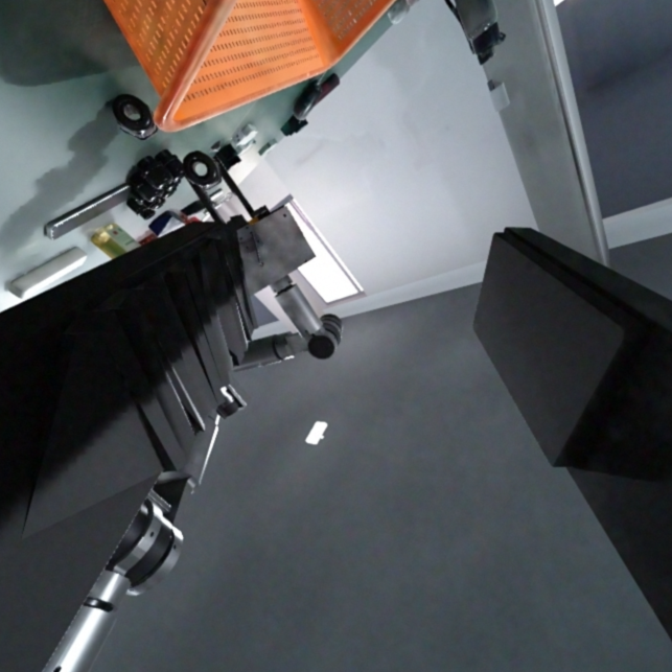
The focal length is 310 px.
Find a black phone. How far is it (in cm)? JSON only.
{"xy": [94, 210], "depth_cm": 58.2}
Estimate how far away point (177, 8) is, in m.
0.204
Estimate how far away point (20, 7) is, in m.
0.213
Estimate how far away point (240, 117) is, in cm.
74.9
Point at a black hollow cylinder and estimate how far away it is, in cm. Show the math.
Location: (211, 180)
Edge pixels: (192, 182), (210, 156)
Size in the image = √((210 − 192)² + (182 − 156)²) = 32 px
Actual size ≈ 3.8 cm
Distance = focal length × actual size / size in the image = 310 × 3.8 / 32 = 36.8 cm
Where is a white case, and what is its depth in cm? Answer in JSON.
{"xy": [63, 260], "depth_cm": 69.9}
